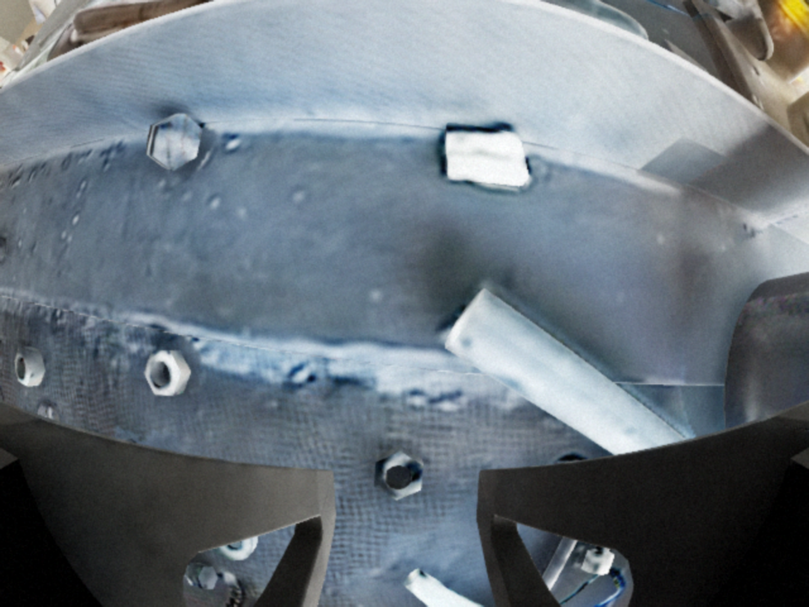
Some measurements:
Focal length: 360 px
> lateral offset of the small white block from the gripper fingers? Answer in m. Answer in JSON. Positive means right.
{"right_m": 0.019}
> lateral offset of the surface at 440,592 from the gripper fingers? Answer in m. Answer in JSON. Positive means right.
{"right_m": 0.011}
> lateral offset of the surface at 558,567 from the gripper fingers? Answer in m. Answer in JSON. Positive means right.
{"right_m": 0.050}
